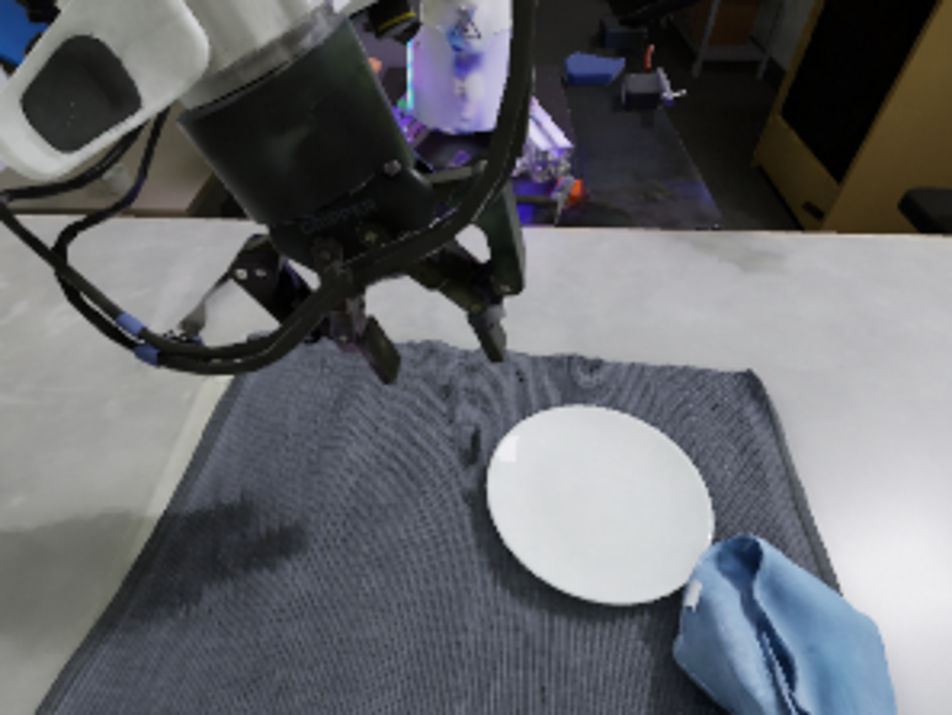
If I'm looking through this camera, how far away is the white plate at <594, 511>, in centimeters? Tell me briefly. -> Close to 35.0 centimetres.
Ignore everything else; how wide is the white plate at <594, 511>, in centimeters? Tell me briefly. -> Somewhere near 13.9 centimetres.
